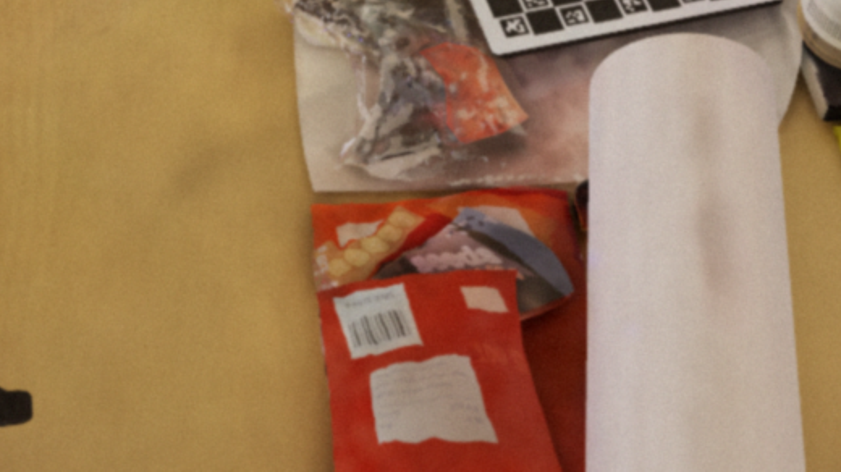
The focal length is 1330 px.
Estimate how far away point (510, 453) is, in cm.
68.1
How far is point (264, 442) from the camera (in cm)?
72.4
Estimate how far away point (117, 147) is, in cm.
83.3
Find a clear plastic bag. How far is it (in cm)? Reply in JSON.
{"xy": [460, 92], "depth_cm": 80.3}
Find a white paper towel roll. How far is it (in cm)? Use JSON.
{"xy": [699, 125], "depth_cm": 70.6}
